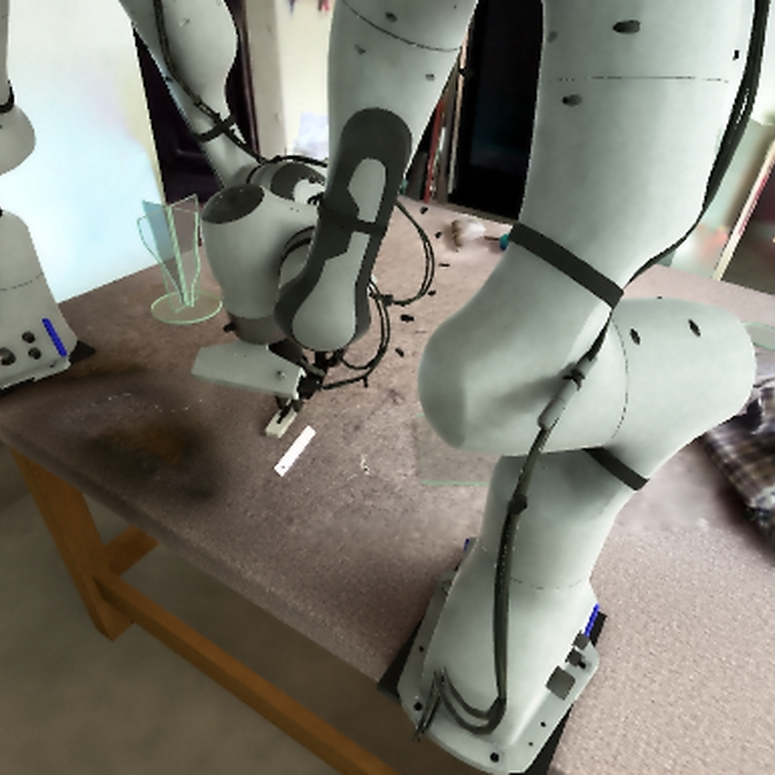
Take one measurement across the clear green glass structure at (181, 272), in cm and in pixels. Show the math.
Real span ≈ 21.3 cm
Endpoints: (170, 205), (189, 322)
Span in pixels = √((189 - 170)² + (322 - 205)²) = 119 px
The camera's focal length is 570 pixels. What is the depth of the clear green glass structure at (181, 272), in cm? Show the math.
Distance = focal length × real span / span in pixels = 570 × 21.3 / 119 = 102.0 cm
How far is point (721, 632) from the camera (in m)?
0.64
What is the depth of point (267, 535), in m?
0.71
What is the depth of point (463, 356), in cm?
37.1
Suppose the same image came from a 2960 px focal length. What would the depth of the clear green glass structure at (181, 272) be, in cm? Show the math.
Distance = focal length × real span / span in pixels = 2960 × 21.3 / 119 = 529.8 cm
